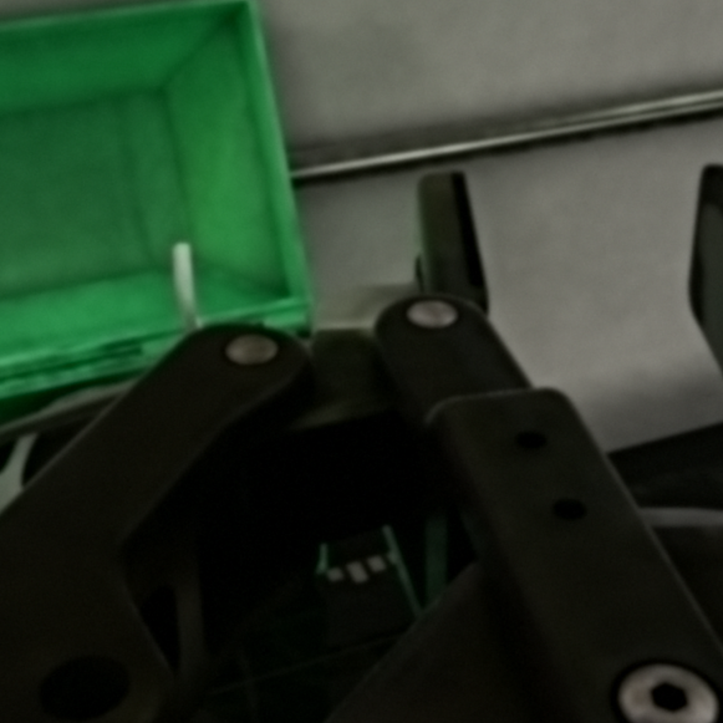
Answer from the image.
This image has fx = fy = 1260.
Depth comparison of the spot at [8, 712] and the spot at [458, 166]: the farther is the spot at [458, 166].
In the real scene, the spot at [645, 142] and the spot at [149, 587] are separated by three hundred fourteen millimetres, point to point.
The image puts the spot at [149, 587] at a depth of one hundred three millimetres.
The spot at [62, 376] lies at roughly two hundred seventy-eight millimetres from the camera.
